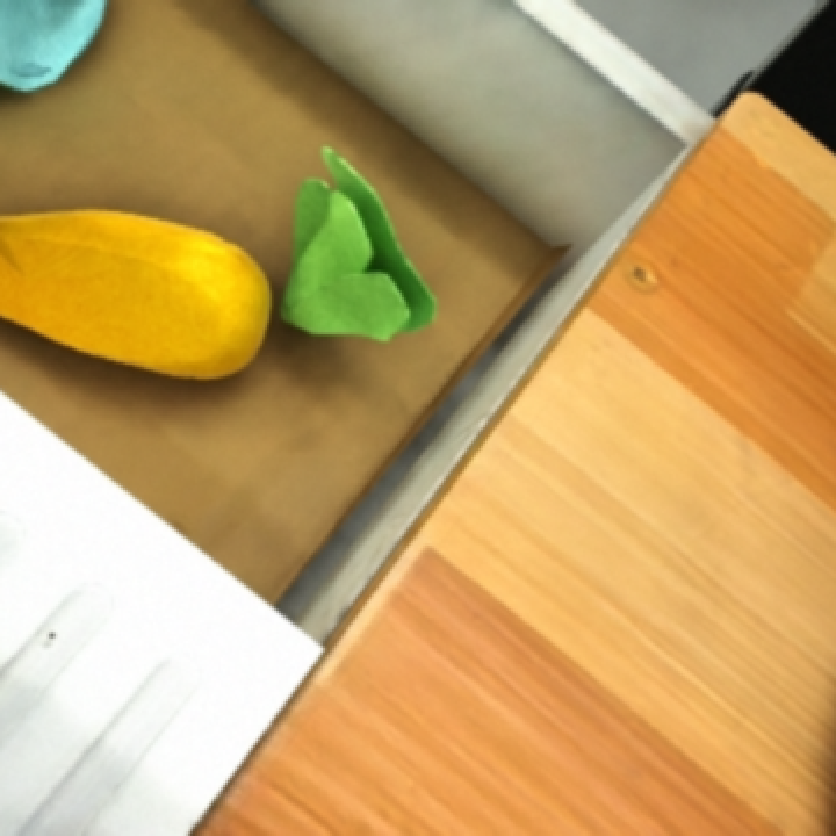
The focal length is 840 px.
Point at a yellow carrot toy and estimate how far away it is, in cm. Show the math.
Location: (68, 272)
Edge pixels: (59, 343), (93, 211)
Size in the image = √((93 − 59)² + (343 − 211)²) = 136 px
Actual size ≈ 3.6 cm
Distance from the camera = focal length × actual size ÷ size in the image = 840 × 3.6 ÷ 136 = 22.2 cm
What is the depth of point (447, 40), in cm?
22.6
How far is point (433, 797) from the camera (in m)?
0.139
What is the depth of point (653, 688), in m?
0.153
